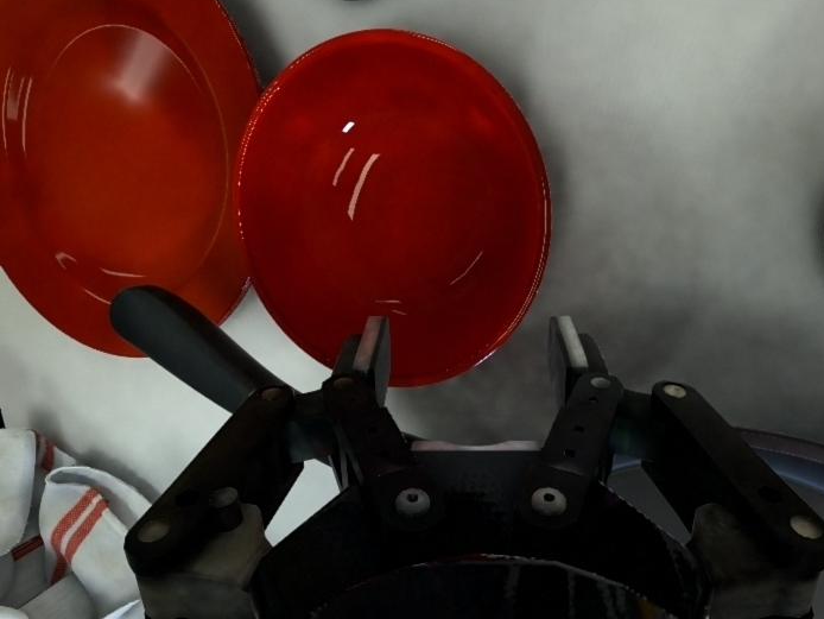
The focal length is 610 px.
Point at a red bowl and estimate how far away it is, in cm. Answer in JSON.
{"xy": [443, 184], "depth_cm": 31.7}
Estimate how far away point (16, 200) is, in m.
0.412
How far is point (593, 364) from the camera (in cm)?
18.4
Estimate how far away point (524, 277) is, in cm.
27.0
